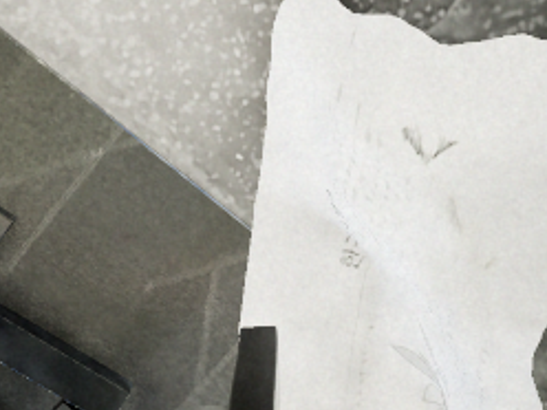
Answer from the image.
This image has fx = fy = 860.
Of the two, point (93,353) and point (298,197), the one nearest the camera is point (298,197).
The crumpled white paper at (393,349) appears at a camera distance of 254mm.
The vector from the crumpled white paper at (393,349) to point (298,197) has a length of 55mm.
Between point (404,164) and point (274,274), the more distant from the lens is point (274,274).
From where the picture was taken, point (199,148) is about 241mm away.
